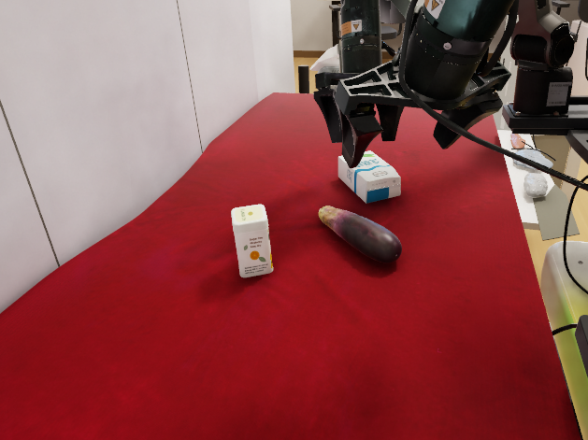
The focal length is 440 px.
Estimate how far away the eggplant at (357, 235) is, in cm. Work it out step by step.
Real span ≈ 4.2 cm
Opposite edges: (352, 246), (366, 218)
Span in pixels = √((366 - 352)² + (246 - 218)²) = 31 px
Distance = focal length · real span / span in pixels = 440 · 4.2 / 31 = 59.6 cm
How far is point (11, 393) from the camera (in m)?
0.418
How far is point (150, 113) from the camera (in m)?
0.769
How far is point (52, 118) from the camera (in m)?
0.572
